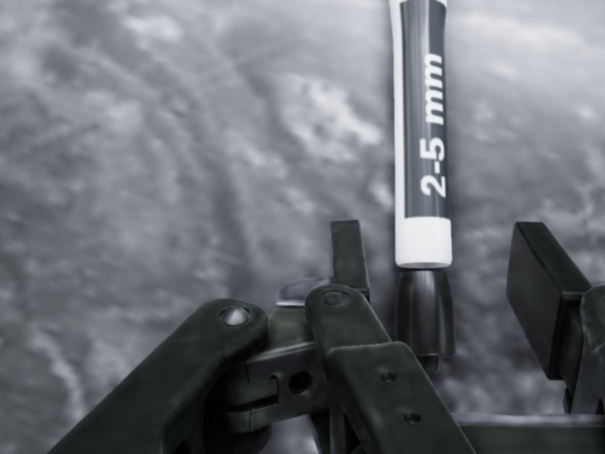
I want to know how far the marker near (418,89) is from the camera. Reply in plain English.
It's roughly 7.2 inches from the lens.
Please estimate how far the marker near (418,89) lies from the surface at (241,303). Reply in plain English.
Roughly 3.6 inches.
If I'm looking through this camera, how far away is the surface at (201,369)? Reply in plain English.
It's roughly 4.0 inches from the lens.
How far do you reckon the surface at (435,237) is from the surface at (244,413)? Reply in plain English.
Around 3.1 inches, point to point.
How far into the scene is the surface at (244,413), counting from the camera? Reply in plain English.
Somewhere near 4.7 inches.
